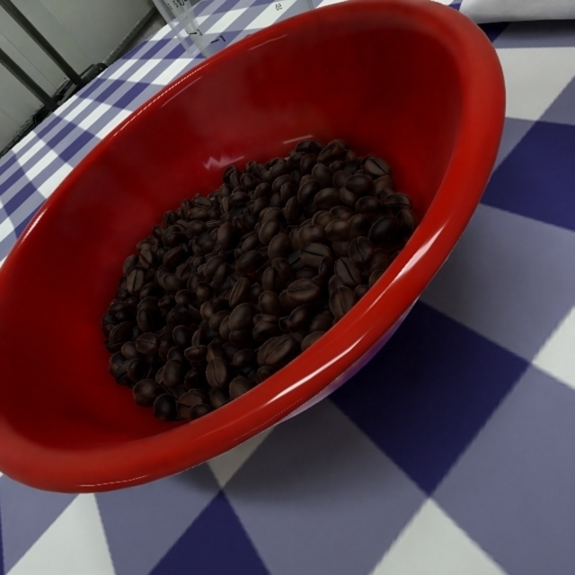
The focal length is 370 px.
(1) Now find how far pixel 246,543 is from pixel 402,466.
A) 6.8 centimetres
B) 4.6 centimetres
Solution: B)
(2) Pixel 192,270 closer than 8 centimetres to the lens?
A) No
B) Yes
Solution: A)
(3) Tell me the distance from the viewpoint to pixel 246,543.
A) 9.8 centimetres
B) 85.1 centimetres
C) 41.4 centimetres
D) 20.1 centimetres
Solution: A)
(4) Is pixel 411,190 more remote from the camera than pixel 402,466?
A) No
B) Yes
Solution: B)
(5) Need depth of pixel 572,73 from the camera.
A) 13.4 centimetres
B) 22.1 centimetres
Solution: A)
